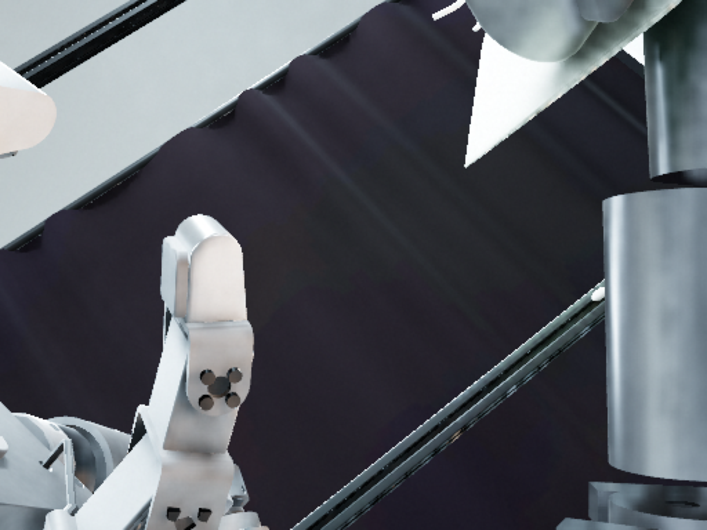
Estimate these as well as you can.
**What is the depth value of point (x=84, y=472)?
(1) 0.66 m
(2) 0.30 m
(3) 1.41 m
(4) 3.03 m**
(2)

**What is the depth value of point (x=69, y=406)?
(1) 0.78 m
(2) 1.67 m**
(2)

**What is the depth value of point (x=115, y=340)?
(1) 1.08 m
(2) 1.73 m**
(2)

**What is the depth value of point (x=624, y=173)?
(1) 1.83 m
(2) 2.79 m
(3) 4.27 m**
(1)

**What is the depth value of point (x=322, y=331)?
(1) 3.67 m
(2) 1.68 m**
(2)

